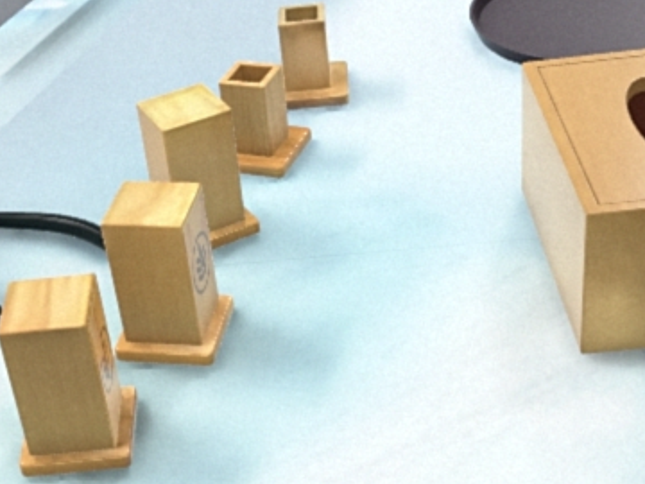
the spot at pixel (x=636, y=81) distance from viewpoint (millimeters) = 745
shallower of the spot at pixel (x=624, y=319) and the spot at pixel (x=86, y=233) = spot at pixel (x=624, y=319)
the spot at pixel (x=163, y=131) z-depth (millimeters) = 741
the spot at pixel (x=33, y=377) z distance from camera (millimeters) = 608
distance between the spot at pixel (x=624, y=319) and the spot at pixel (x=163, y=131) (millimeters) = 264
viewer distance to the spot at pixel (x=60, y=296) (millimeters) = 615
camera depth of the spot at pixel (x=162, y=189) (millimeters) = 689
